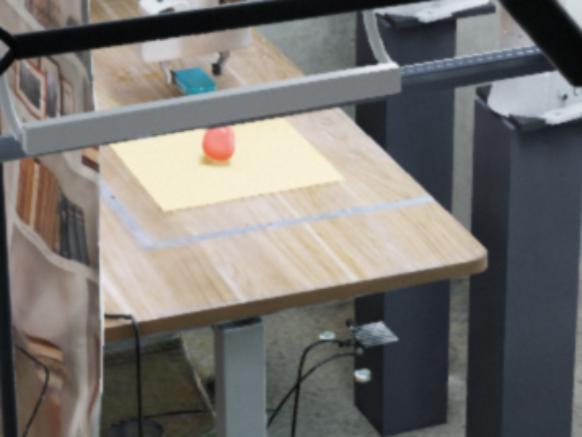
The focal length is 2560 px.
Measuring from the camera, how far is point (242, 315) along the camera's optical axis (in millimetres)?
3692

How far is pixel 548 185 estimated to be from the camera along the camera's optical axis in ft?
14.134

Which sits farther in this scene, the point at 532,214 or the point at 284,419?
the point at 284,419

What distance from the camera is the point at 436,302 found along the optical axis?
4.943 m

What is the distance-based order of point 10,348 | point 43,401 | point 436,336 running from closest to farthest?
point 10,348 < point 43,401 < point 436,336

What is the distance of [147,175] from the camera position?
4068 mm

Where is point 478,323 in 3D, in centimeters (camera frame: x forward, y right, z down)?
(449.7, 32.9, 18.5)

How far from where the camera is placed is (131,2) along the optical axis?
476.1 centimetres

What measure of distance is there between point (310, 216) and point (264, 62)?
2.043ft

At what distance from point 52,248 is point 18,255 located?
0.418 feet

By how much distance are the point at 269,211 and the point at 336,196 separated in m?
0.116

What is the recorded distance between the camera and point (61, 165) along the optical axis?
3355mm

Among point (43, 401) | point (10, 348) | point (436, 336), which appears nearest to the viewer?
point (10, 348)

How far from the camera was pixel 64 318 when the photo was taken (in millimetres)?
3459

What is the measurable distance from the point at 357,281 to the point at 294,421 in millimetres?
833

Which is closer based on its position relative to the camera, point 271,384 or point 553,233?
point 553,233

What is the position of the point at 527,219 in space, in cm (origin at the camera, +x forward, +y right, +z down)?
(432.0, 39.9, 0.1)

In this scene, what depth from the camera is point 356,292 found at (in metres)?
3.747

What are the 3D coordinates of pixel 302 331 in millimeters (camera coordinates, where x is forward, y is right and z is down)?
(5425, 24, 240)

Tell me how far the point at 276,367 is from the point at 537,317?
0.994 m

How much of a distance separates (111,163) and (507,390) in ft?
2.757

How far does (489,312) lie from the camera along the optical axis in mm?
4443
